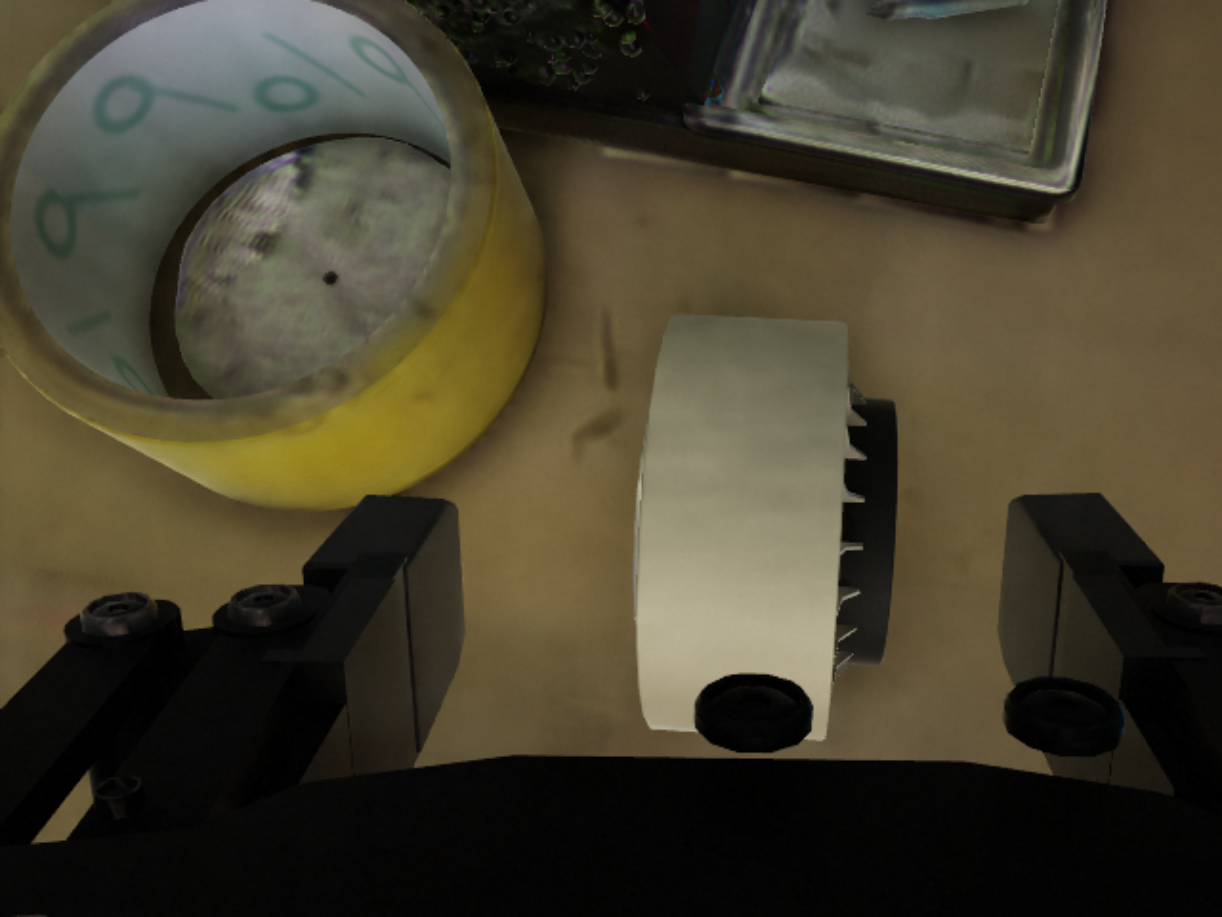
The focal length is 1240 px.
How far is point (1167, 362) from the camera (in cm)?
24.0
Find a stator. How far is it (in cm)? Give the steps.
Position in the image: (818, 505)
Edge pixels: (635, 520), (895, 534)
Size in the image = √((895 - 635)² + (534 - 520)²) = 260 px
Physical size ≈ 3.8 cm
Depth = focal length × physical size / size in the image = 1240 × 3.8 / 260 = 18.1 cm
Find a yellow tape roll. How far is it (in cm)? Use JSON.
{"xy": [149, 83], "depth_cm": 22.6}
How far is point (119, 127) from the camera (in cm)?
22.8
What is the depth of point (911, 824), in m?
0.060
